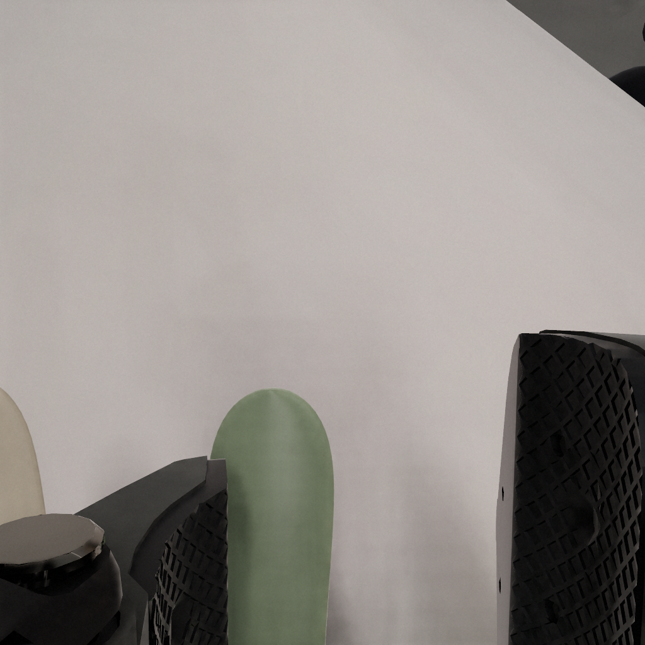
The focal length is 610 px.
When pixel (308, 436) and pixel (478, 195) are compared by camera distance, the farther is pixel (478, 195).
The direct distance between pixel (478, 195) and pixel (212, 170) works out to 4.1 inches.
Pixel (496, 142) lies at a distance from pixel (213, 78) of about 5.0 inches.
